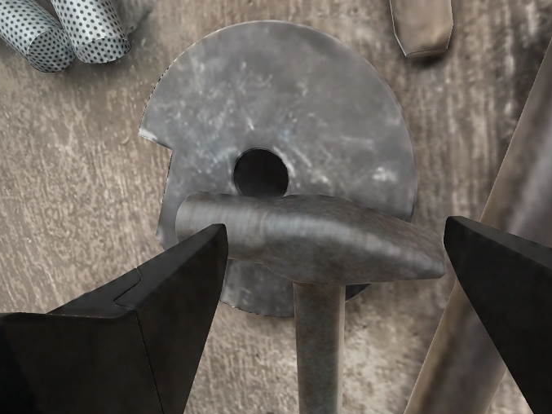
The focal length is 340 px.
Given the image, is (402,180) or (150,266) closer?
(150,266)

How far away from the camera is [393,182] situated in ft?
0.60

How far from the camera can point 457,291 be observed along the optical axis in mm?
212

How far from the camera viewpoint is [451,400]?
214mm

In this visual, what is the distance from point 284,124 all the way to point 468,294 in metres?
0.14

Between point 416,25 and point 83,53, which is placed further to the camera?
point 83,53

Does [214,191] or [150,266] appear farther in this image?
[214,191]

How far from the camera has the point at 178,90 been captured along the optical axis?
216 millimetres

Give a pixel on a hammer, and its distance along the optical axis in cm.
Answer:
[315,223], 15.8 cm

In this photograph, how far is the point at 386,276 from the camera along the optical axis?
6.12 inches

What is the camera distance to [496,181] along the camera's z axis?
0.19m

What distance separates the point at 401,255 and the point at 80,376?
0.420ft

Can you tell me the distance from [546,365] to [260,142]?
6.59 inches

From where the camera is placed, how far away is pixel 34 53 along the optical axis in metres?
0.31

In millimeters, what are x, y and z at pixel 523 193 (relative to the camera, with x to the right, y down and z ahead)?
(133, -8, 175)

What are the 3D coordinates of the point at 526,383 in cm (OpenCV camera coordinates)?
(5.7, 4.0, 7.6)

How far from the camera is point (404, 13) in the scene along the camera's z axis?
0.20m

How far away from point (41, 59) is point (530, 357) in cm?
38.3
